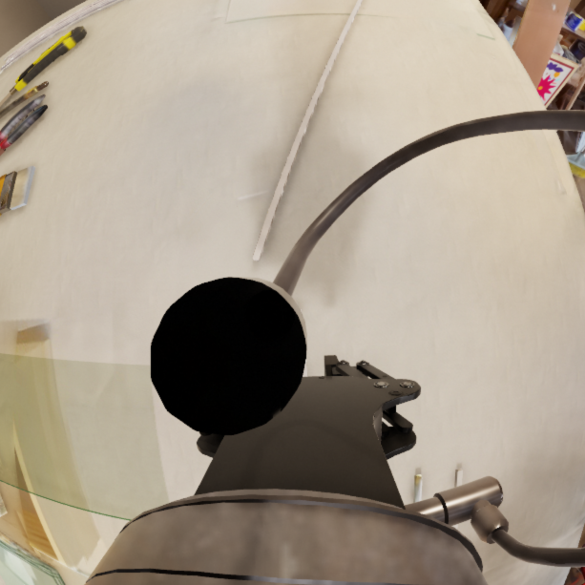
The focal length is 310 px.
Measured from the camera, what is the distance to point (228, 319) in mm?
29

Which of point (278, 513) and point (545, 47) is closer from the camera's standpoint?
point (278, 513)

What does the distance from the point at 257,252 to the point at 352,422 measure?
159 millimetres

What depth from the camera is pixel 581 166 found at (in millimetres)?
1040

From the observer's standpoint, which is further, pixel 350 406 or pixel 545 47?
pixel 545 47

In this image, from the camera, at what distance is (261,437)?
7.7 centimetres

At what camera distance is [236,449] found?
7.1 cm

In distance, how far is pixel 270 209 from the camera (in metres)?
0.224

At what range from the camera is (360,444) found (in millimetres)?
70

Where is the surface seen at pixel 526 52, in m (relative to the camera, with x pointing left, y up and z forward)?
(-0.800, 0.870, 0.629)

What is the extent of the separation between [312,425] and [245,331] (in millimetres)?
62

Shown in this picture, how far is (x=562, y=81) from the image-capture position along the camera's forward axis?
85.7 cm

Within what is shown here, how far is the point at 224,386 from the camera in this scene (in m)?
0.022

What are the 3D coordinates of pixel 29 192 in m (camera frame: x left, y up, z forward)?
(0.304, 0.118, 0.252)

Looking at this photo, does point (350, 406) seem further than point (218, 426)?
Yes

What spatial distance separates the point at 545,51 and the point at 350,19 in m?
1.137

